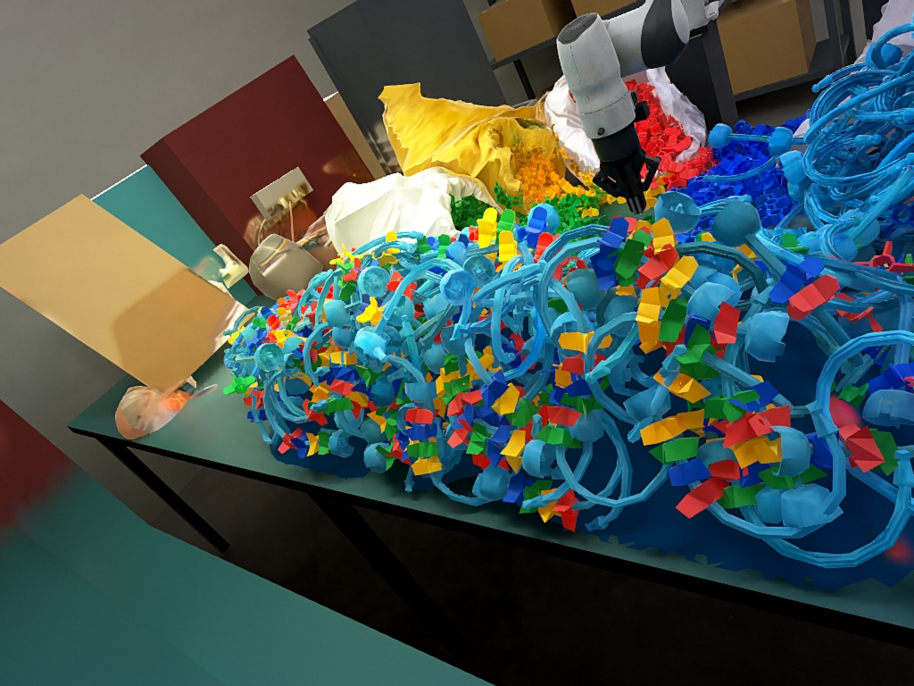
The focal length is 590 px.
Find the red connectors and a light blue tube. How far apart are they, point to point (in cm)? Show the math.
Red connectors: at (703, 151), depth ≈ 125.1 cm
Light blue tube: at (723, 134), depth ≈ 116.3 cm
Offset across the image ≈ 0.5 cm
Depth offset = 125.1 - 116.3 = 8.8 cm
Straight-line distance = √(offset across the image² + depth offset²) = √(0.5² + 8.8²) = 8.8 cm
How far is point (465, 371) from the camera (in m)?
0.78
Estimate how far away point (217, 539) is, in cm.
227.4
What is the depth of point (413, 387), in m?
0.80
